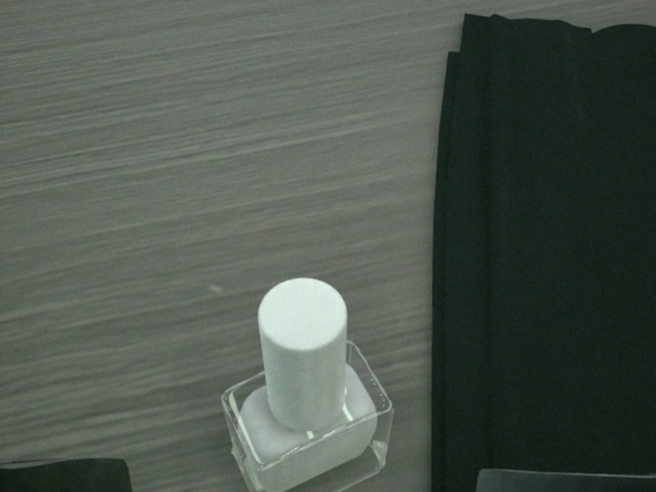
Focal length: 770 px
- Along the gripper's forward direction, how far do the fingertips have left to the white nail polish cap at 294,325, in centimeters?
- Around 3.4 cm forward.
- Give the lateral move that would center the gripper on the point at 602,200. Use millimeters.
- Looks like 87 mm to the right.
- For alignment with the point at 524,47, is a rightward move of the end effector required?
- yes
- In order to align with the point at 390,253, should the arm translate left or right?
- Right, I think.
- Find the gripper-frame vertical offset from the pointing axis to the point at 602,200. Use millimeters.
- The up/down offset of the point at 602,200 from the tool axis, in gripper coordinates, is 26 mm down.
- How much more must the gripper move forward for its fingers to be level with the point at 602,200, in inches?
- Around 5.3 in forward.
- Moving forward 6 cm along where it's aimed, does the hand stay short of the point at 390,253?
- yes
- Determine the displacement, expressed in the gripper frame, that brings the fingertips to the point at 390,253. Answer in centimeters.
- It's 2.2 cm to the right, 3.6 cm down and 12.1 cm forward.
